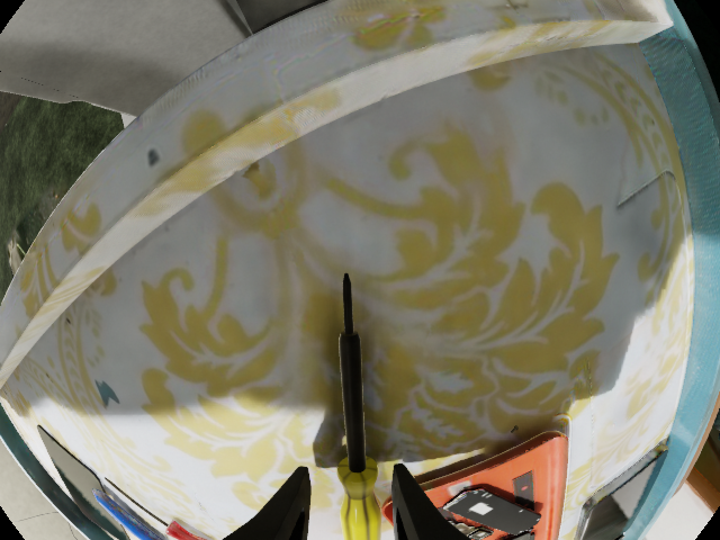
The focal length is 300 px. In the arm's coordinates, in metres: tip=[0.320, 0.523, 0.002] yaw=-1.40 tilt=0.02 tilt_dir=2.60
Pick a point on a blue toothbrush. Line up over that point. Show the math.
Blue toothbrush: at (155, 536)
Spot straight below the gripper: (351, 466)
Offset right in the image ≈ -0.149 m
Offset up in the image ≈ -0.132 m
Image right, in the arm's axes = (cos(yaw), sin(yaw)) = (cos(-1.40), sin(-1.40)) = (0.170, -0.985)
Image up, in the arm's axes = (-sin(yaw), cos(yaw)) = (0.985, 0.170)
Move = offset right × image right + offset up × image up = -0.149 × (0.170, -0.985) + (-0.132) × (0.985, 0.170) = (-0.155, 0.124) m
Goal = tip + move = (0.320, 0.523) + (-0.155, 0.124) = (0.165, 0.647) m
Distance to move = √((-0.155)² + 0.124²) = 0.198 m
Lined up already (within 0.02 m)? 0.198 ≥ 0.02, so no
